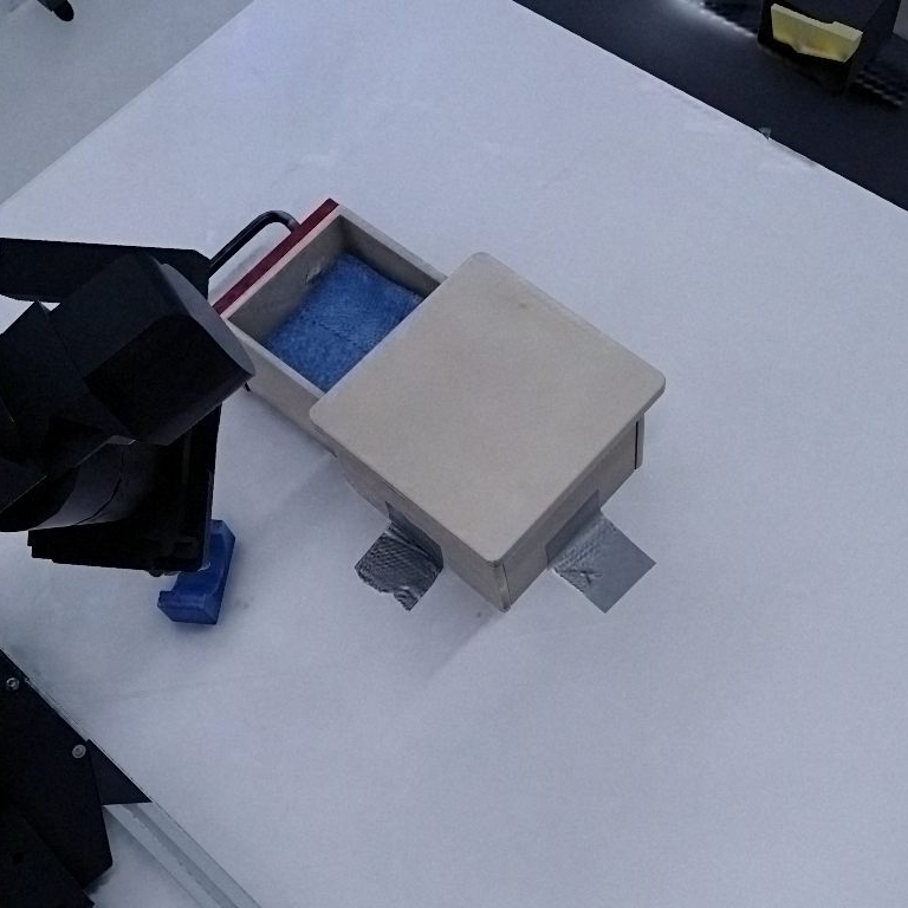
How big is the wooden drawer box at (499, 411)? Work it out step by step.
Real size ≈ 15.6 cm
Endpoints: (404, 515), (584, 319)
Apparent size = √((584 - 404)² + (515 - 319)²) = 266 px
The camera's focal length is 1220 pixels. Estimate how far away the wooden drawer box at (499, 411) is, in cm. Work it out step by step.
Distance from the camera = focal length × real size / apparent size = 1220 × 15.6 / 266 = 71.5 cm
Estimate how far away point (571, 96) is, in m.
0.927
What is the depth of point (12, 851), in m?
0.678
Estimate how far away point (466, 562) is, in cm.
71.1
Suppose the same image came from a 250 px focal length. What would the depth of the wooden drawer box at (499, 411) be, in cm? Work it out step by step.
Distance from the camera = focal length × real size / apparent size = 250 × 15.6 / 266 = 14.7 cm
